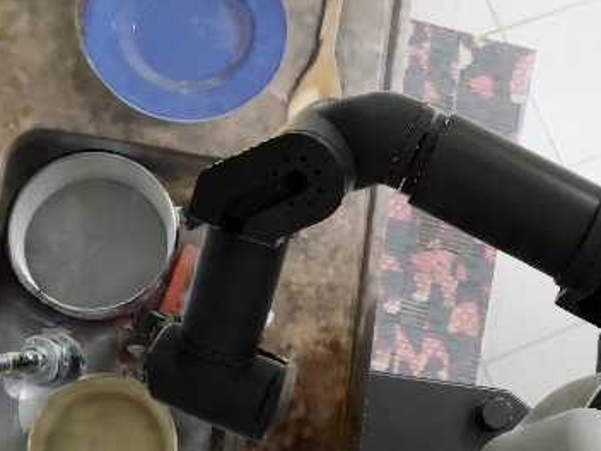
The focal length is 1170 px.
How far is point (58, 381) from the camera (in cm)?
104.8
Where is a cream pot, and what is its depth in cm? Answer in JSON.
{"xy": [77, 445], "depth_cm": 138.4}
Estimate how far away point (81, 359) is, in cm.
106.7
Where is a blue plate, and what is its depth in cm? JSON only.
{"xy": [156, 23], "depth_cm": 137.0}
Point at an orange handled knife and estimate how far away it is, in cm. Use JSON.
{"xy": [171, 299], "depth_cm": 143.3}
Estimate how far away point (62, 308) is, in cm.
132.2
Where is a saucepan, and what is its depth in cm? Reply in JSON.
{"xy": [120, 251], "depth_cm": 142.6}
